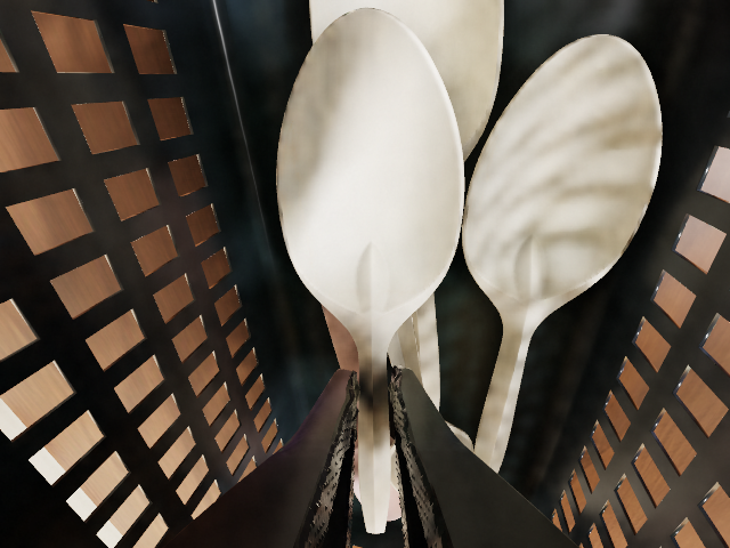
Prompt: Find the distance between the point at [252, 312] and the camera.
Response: From where the picture was taken, the point at [252, 312] is about 10.7 cm away.

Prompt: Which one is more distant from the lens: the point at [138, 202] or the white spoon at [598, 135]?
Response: Between the point at [138, 202] and the white spoon at [598, 135], the more distant from the lens is the point at [138, 202].

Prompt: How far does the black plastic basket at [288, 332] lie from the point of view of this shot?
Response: The estimated depth of the black plastic basket at [288, 332] from the camera is 12.7 cm.

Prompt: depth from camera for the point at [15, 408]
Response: The estimated depth of the point at [15, 408] from the camera is 22.3 cm.

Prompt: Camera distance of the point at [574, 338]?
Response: The depth at the point at [574, 338] is 10.2 cm.

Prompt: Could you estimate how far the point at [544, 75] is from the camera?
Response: The point at [544, 75] has a depth from the camera of 6.0 cm.

